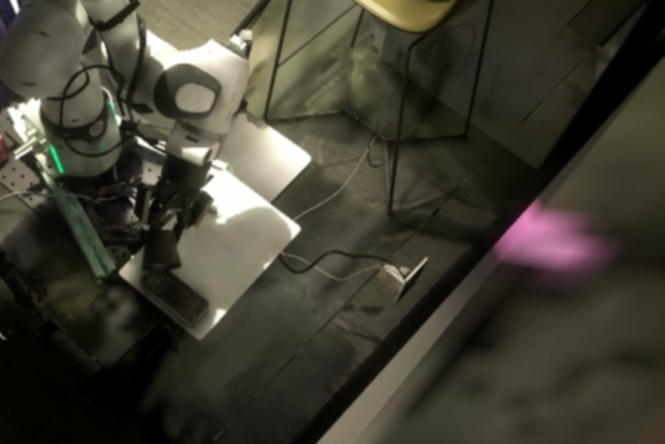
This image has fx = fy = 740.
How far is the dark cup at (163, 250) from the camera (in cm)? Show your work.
Physical size ≈ 5.8 cm
Edges: (144, 250), (178, 250)
Apparent size = 178 − 144 = 34 px
Depth = focal length × physical size / apparent size = 740 × 5.8 / 34 = 126.2 cm
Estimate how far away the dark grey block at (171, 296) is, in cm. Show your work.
Physical size ≈ 5.7 cm
Edges: (163, 307), (183, 282)
Apparent size = √((183 − 163)² + (307 − 282)²) = 32 px
Depth = focal length × physical size / apparent size = 740 × 5.7 / 32 = 131.8 cm
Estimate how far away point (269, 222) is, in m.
1.433
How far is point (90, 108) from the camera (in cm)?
130.6
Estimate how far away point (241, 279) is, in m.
1.374
